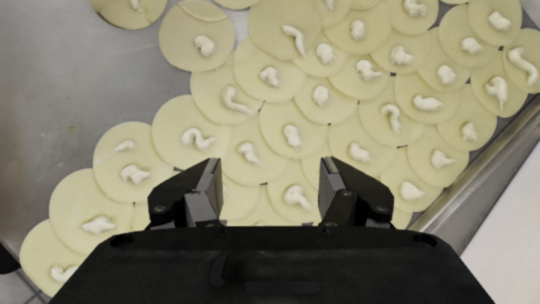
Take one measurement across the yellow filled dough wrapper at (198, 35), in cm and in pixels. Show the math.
True size ≈ 8.6 cm
Edges: (158, 35), (234, 35)
Apparent size = 234 - 158 = 76 px
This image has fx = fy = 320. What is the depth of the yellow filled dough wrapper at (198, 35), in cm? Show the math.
Distance = focal length × true size / apparent size = 320 × 8.6 / 76 = 36.2 cm
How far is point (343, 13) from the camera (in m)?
0.396
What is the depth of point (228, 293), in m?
0.060
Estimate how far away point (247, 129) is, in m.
0.376
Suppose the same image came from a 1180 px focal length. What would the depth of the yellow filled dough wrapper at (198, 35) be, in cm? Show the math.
Distance = focal length × true size / apparent size = 1180 × 8.6 / 76 = 133.5 cm
